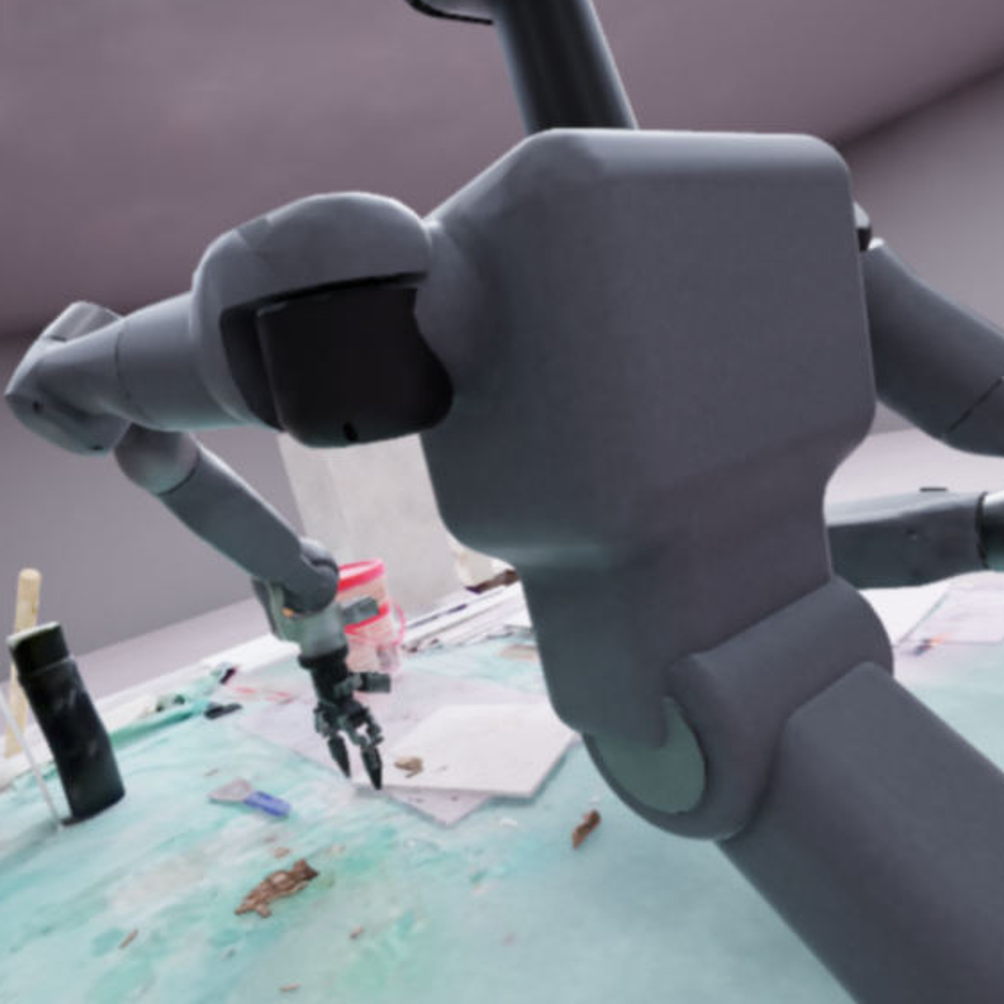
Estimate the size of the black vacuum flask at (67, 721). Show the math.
True size ≈ 33.4 cm
Edges: (31, 629), (103, 809)
Apparent size = √((103 − 31)² + (809 − 629)²) = 194 px
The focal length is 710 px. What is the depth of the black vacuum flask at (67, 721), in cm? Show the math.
Depth = focal length × true size ÷ apparent size = 710 × 33.4 ÷ 194 = 122.2 cm
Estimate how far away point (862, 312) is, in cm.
48.4
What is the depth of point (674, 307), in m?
0.38
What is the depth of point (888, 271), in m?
0.55
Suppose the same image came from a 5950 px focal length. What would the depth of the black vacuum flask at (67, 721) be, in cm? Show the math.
Depth = focal length × true size ÷ apparent size = 5950 × 33.4 ÷ 194 = 1024.4 cm
